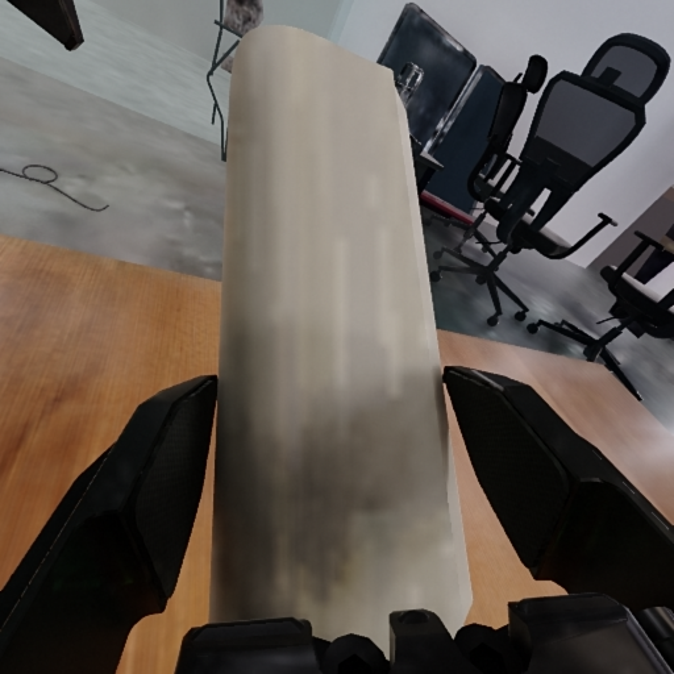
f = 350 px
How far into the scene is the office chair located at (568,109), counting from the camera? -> 146.9 cm.
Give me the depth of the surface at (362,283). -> Roughly 9.2 cm from the viewpoint.
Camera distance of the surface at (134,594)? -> The camera is 6.0 cm from the surface at (134,594).
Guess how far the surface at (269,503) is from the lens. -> Depth: 7.1 cm.
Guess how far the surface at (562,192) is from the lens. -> 162.2 cm from the camera.
